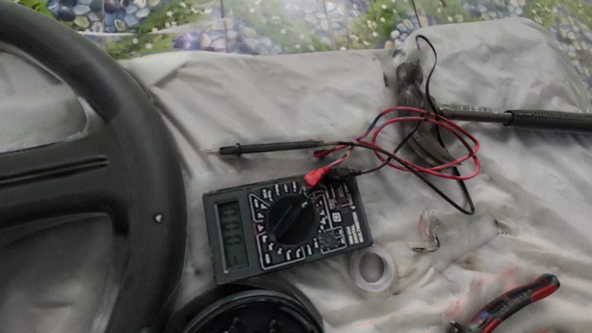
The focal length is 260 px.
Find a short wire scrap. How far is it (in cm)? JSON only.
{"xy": [424, 251], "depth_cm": 23.7}
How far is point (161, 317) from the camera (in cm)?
18.2
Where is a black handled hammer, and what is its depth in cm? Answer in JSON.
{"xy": [526, 116], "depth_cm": 28.0}
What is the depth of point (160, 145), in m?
0.207
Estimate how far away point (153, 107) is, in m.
0.225
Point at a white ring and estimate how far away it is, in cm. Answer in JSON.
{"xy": [354, 267], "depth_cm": 21.9}
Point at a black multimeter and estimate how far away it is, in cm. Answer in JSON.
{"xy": [296, 225], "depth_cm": 20.7}
